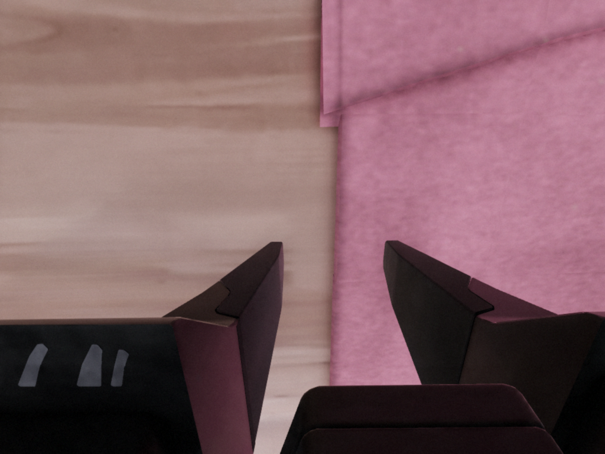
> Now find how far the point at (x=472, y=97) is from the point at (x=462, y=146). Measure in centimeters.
1.8 cm.
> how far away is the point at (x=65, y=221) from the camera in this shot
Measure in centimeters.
14.0 cm.
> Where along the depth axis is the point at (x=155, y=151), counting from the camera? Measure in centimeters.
13.0 cm.
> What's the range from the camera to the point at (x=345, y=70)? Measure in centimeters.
11.4 cm.
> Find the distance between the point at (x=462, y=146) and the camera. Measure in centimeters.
13.1 cm.
